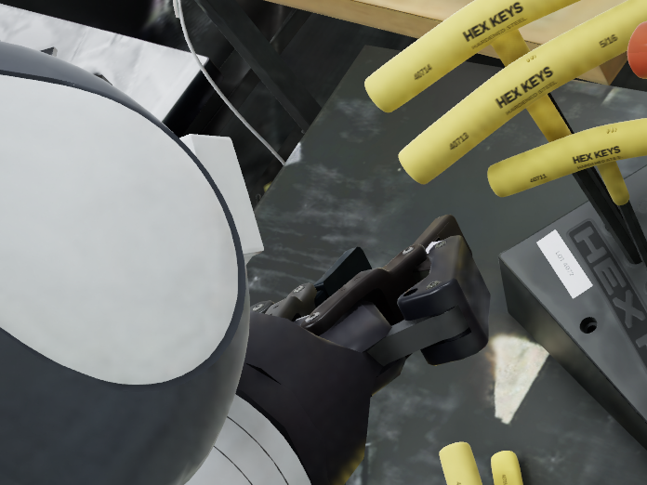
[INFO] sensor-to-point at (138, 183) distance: 0.285 m
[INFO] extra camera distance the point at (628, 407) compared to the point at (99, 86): 0.392 m
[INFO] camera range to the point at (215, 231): 0.298 m
